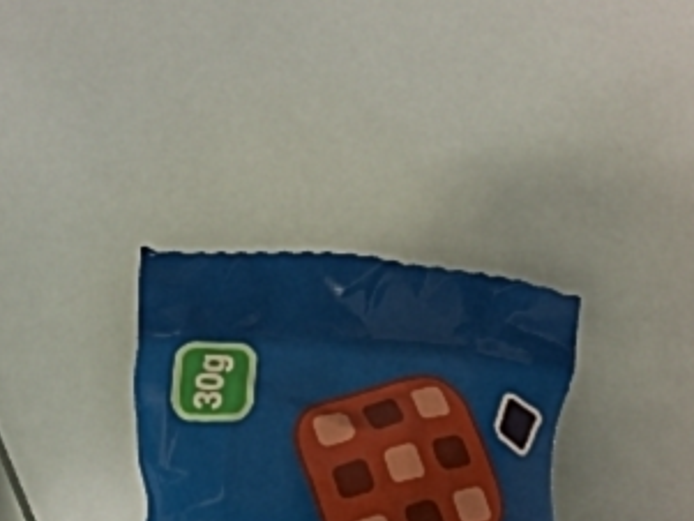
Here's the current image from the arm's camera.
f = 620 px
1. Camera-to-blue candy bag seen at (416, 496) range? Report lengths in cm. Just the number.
7.5
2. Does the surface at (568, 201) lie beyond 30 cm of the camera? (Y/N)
N.
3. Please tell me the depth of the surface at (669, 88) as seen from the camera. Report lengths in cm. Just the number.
16.4
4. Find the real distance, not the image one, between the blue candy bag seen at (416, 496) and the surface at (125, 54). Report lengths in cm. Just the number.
12.4
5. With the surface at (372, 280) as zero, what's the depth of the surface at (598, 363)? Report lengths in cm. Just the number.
5.0
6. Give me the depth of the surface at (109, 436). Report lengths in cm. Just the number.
12.2
